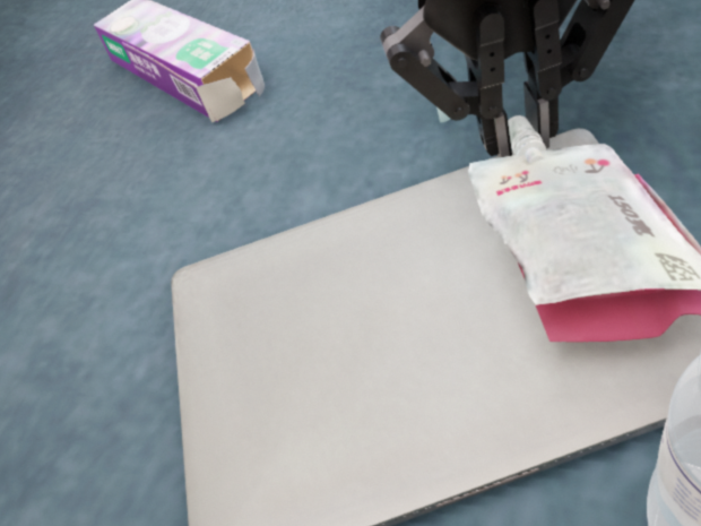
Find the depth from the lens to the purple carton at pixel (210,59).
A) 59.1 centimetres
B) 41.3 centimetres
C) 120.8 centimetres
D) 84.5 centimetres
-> A
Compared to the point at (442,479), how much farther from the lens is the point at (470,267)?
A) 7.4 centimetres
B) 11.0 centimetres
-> A
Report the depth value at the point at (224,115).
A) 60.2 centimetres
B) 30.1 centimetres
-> A
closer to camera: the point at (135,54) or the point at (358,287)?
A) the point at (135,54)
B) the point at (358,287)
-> B
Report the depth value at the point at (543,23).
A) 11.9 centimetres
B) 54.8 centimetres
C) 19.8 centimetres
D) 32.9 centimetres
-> D
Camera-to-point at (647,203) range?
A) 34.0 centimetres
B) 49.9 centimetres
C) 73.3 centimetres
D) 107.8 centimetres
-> A
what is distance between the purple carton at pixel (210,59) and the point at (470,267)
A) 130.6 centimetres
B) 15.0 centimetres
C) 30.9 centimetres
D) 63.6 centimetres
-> C
